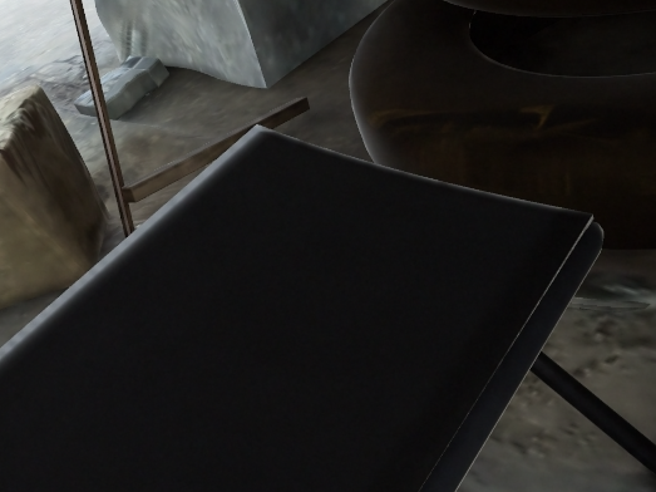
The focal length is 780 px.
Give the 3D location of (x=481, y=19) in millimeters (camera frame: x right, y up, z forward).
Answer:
(190, 281, 976)

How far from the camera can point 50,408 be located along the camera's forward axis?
0.32 metres

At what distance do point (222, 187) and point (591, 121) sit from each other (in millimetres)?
280

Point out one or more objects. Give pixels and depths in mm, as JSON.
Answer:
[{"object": "block", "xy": [23, 205], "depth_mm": 716}, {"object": "black folding stool", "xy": [334, 429], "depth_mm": 271}]

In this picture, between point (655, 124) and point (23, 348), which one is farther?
point (655, 124)

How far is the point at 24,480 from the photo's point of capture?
0.30 m

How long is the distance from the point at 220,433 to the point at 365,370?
5.9 centimetres

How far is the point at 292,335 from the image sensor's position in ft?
1.04

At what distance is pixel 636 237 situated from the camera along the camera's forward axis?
1.812 feet

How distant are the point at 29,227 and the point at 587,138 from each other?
19.72 inches

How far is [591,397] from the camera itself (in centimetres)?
43.0

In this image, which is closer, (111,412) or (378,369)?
(378,369)

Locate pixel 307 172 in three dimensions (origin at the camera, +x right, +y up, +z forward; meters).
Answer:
(-0.011, 0.039, 0.419)

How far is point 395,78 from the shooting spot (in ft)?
2.34

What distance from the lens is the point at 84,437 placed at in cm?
30.5

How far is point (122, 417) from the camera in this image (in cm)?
30.9

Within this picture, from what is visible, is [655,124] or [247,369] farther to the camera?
[655,124]

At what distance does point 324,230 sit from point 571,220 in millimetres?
113
